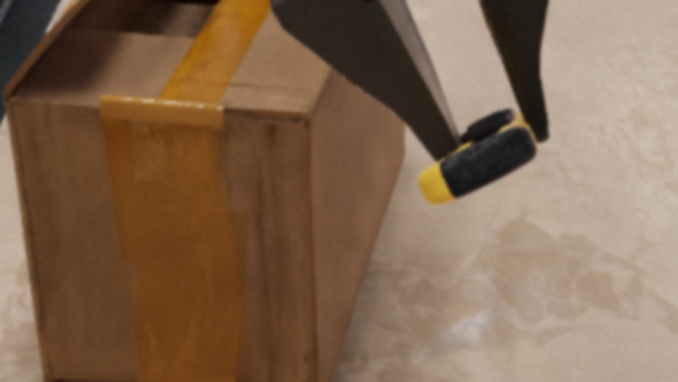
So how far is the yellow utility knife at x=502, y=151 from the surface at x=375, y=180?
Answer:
around 30.7 cm
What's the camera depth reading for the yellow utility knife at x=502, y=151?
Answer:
around 38.0 cm
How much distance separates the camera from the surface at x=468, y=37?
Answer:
around 89.5 cm
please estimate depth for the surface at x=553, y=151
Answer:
around 78.1 cm
